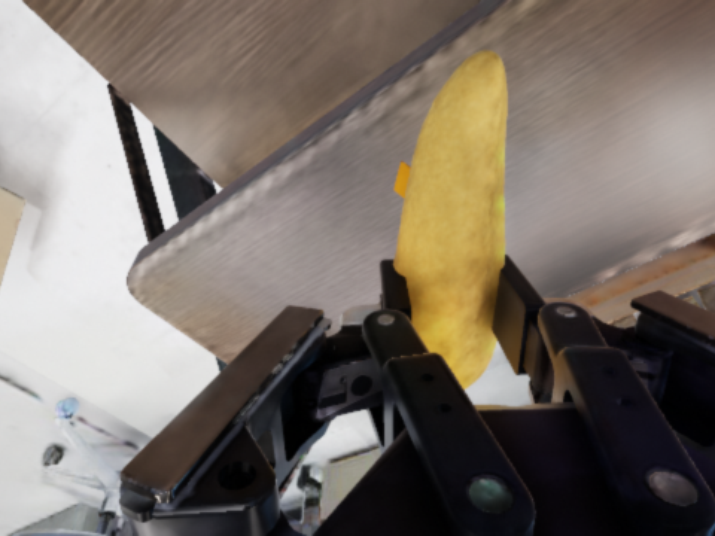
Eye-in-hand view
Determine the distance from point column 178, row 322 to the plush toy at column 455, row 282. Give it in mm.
169
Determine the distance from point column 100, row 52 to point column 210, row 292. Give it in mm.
169
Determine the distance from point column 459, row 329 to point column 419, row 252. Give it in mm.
29
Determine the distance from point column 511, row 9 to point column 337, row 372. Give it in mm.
129
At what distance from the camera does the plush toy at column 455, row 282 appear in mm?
149
